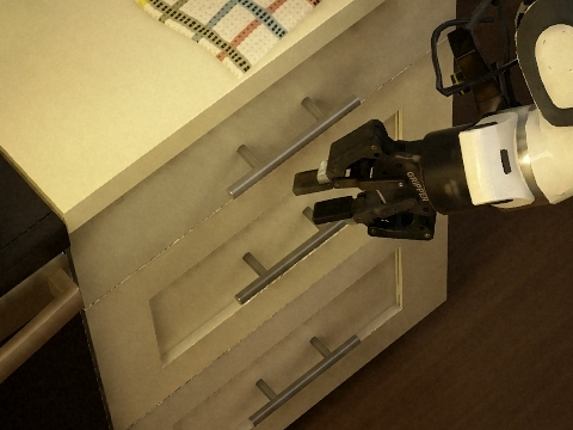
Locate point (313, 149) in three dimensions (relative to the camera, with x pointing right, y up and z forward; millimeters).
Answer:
(25, 61, 2533)

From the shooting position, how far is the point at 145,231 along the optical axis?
7.899ft

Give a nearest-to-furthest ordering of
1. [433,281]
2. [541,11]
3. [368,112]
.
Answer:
1. [541,11]
2. [368,112]
3. [433,281]

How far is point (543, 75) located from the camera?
222.6cm

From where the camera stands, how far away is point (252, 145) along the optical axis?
2.434 m

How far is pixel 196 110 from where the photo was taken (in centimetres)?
228.2

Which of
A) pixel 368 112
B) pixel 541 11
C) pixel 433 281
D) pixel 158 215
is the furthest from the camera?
pixel 433 281

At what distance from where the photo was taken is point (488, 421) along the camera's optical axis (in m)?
3.126

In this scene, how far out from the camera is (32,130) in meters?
2.279

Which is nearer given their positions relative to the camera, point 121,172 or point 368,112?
point 121,172

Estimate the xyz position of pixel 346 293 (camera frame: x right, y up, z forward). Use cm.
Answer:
(6.5, -8.4, 288.0)

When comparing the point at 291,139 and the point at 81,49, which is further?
the point at 291,139

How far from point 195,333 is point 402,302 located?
0.388 meters

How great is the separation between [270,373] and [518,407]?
14.99 inches

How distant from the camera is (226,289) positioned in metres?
2.648

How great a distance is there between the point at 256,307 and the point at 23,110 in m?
0.493

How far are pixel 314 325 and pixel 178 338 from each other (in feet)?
0.874

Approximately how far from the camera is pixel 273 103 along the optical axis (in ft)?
7.886

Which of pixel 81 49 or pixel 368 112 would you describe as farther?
pixel 368 112

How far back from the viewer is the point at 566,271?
321.4 cm

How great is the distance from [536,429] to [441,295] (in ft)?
0.674

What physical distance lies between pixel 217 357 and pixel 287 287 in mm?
101

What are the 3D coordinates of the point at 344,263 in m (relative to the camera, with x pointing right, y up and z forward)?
(0.060, -0.050, 2.790)
